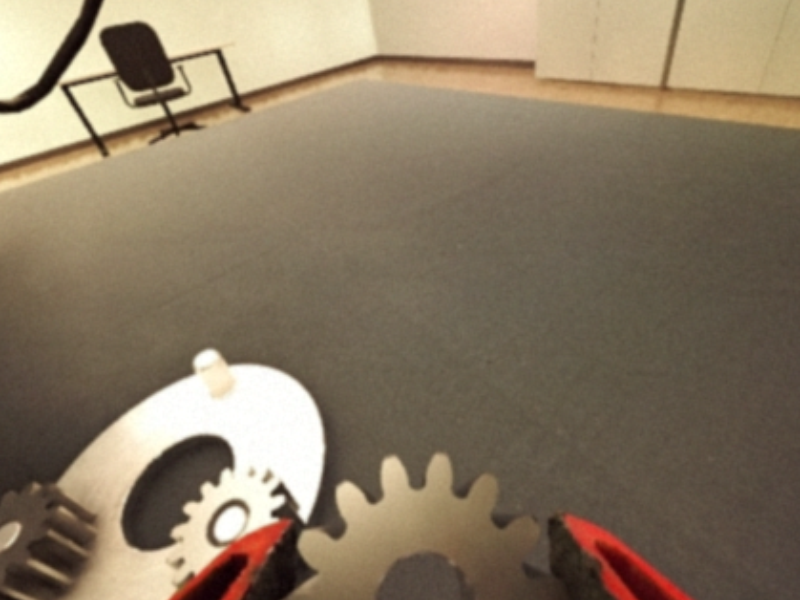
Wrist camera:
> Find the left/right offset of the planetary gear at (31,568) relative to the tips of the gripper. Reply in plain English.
The left-right offset of the planetary gear at (31,568) with respect to the end effector is 5.6 inches to the left.
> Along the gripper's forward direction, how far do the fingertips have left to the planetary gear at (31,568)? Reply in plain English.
For the fingertips to be even with the planetary gear at (31,568), the arm must advance 3.1 inches.
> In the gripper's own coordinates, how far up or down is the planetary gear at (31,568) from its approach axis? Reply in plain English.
The up/down offset of the planetary gear at (31,568) from the tool axis, in the gripper frame, is 2.2 inches down.
